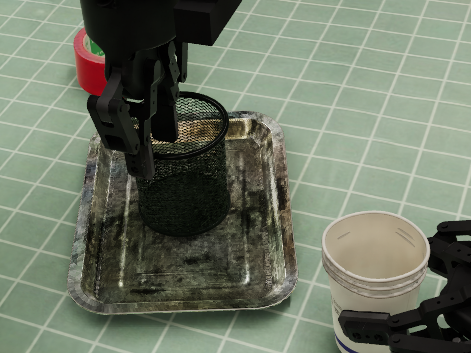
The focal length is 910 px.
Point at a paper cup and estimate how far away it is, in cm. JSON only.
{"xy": [366, 242], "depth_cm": 67.5}
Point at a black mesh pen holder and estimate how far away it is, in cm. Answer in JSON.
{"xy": [196, 211], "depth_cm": 78.5}
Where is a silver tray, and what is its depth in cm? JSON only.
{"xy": [117, 244], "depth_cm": 80.5}
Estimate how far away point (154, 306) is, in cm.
72.3
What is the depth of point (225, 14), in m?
0.605
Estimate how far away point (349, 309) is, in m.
0.641
